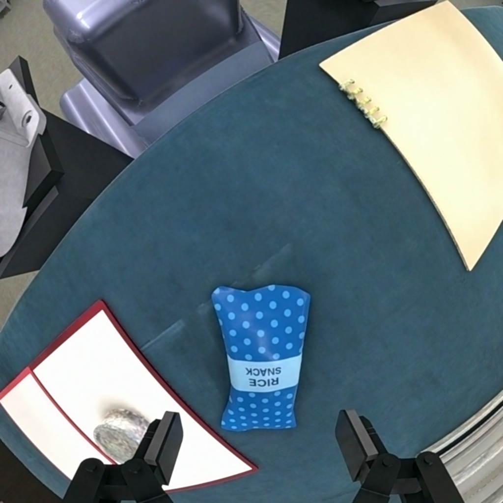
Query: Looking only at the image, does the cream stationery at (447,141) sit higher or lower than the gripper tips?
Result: Higher
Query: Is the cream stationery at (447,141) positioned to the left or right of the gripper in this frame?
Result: right
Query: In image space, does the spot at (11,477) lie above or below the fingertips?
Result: Below
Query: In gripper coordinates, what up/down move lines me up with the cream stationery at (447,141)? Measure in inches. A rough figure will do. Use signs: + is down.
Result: -7
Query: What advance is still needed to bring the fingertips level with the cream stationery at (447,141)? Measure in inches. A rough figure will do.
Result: 2
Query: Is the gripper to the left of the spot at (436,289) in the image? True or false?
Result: True
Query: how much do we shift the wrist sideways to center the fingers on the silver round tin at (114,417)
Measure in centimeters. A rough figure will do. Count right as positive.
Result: -12
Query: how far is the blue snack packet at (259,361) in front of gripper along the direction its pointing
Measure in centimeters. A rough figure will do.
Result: 4
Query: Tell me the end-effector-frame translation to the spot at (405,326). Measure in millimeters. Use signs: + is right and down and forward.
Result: 119, -27, 56
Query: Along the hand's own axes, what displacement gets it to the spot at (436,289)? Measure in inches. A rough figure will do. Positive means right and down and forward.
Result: 6, -2, 2
